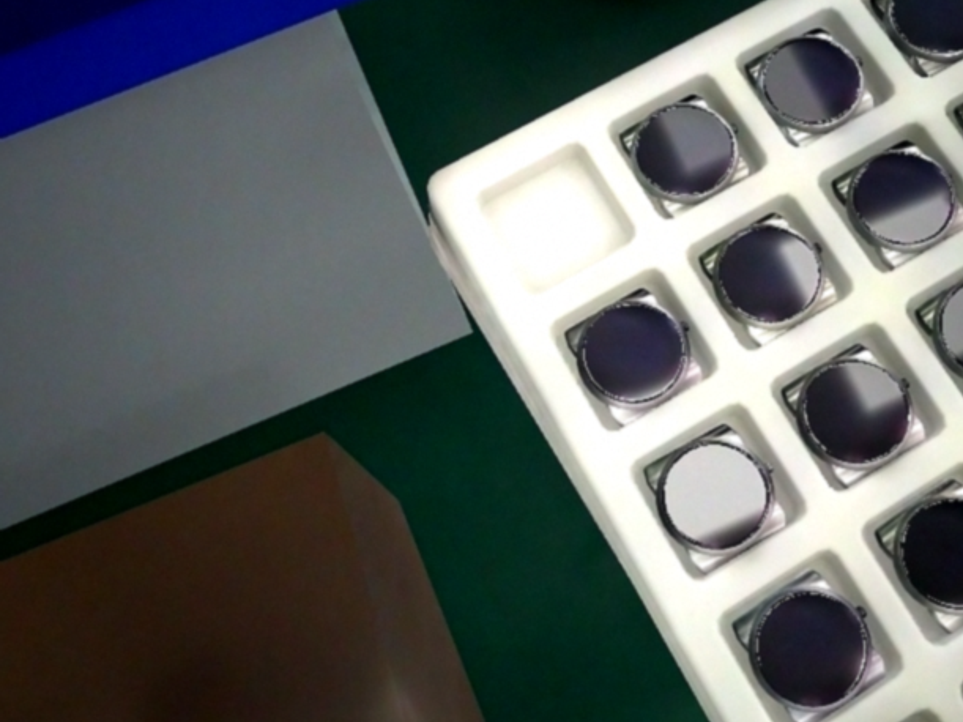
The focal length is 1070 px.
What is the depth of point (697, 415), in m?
0.451
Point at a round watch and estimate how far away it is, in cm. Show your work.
Location: (831, 658)
Edges: (774, 591), (849, 701)
Apparent span = √((849 − 774)² + (701 − 591)²) = 133 px
Real span ≈ 5.1 cm
Distance = focal length × real span / apparent span = 1070 × 5.1 / 133 = 41.0 cm
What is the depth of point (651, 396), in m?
0.455
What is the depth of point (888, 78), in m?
0.489
